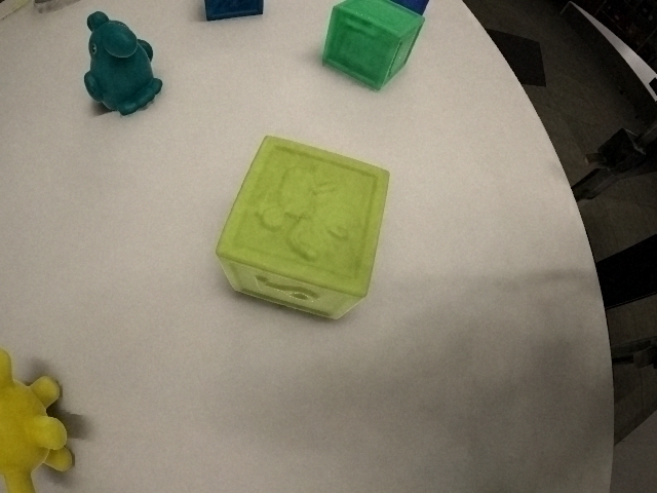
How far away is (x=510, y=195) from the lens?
8.15 inches

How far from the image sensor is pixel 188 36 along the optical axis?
0.218 m

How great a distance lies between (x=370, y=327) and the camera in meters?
0.155

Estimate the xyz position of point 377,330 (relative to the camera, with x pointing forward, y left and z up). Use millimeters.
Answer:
(155, -25, -43)

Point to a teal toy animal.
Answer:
(123, 68)

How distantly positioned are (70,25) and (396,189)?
0.415m

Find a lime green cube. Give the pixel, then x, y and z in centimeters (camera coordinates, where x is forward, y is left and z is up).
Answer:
[297, 202], at (11.2, 1.1, 1.6)

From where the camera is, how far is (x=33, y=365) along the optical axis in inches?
4.40

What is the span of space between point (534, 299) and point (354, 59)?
0.213 metres

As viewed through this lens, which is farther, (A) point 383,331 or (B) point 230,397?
(A) point 383,331

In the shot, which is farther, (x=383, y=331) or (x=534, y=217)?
(x=534, y=217)

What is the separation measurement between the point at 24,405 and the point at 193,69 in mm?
243

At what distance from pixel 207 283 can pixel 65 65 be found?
27.4 cm

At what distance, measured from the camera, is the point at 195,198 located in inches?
6.47

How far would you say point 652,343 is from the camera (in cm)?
15.1

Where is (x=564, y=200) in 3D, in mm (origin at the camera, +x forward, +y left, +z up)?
(220, -207, 40)

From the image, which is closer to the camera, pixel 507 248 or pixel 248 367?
pixel 248 367

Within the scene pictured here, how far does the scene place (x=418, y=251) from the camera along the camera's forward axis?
6.92 inches

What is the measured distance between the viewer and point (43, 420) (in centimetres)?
7.7
